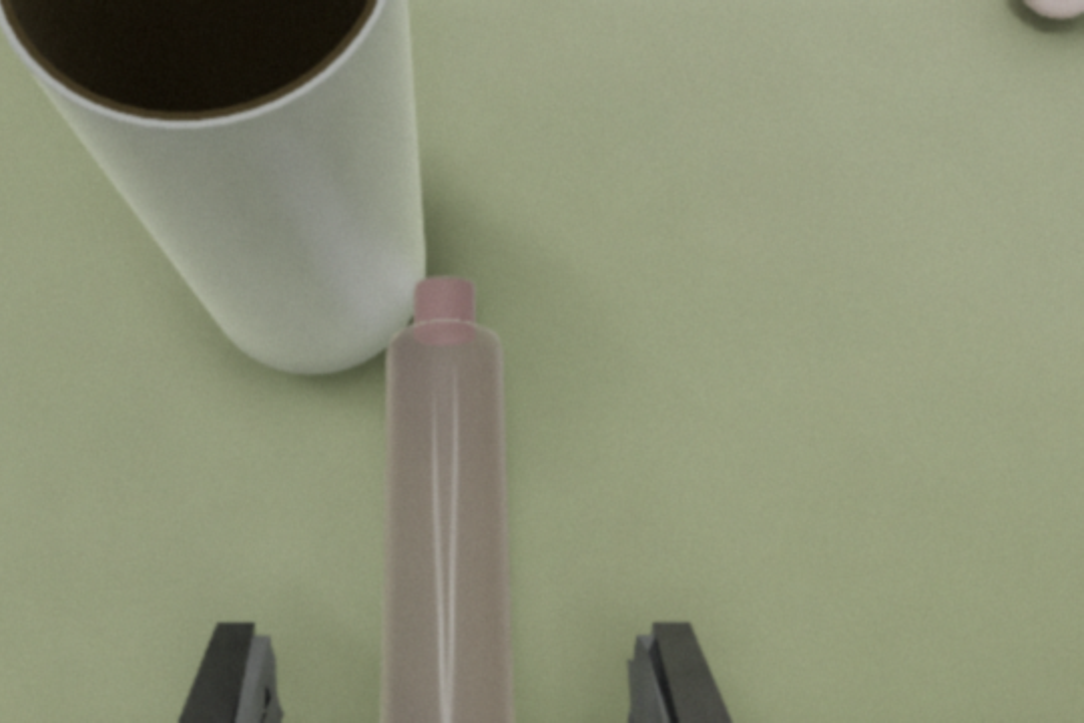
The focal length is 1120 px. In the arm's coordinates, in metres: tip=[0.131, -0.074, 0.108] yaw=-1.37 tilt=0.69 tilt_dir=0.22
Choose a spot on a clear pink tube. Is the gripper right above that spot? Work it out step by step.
Clear pink tube: at (438, 549)
Where the gripper would land: (452, 671)
Offset right in the picture ≈ -0.002 m
Offset up in the picture ≈ 0.018 m
Picture right, in the arm's axes = (cos(yaw), sin(yaw)) = (cos(-1.37), sin(-1.37)) = (0.199, -0.980)
Picture up, in the arm's axes = (-sin(yaw), cos(yaw)) = (0.980, 0.199)
Move = offset right · picture right + offset up · picture up = -0.002 · (0.199, -0.980) + 0.018 · (0.980, 0.199) = (0.017, 0.006) m
Goal = tip + move = (0.131, -0.074) + (0.017, 0.006) = (0.148, -0.068) m
Distance to move = √(0.017² + 0.006²) = 0.018 m
Lined up (within 0.02 m)? 0.018 < 0.02, so yes
